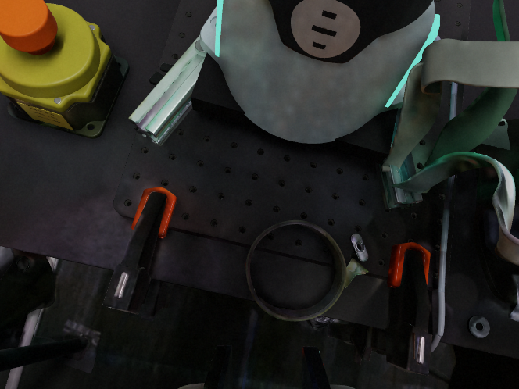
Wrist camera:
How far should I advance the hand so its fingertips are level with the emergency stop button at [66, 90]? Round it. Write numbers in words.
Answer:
fourteen centimetres
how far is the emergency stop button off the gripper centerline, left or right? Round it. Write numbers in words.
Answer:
sixteen centimetres to the left
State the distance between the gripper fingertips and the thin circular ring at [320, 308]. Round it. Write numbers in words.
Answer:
fourteen centimetres
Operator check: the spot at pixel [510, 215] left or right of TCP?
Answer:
right
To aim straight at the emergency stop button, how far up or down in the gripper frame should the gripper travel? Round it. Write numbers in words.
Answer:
fifteen centimetres up
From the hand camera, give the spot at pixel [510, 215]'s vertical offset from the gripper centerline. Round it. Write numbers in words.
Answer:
six centimetres up
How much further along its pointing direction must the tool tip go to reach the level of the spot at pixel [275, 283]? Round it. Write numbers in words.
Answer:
fifteen centimetres
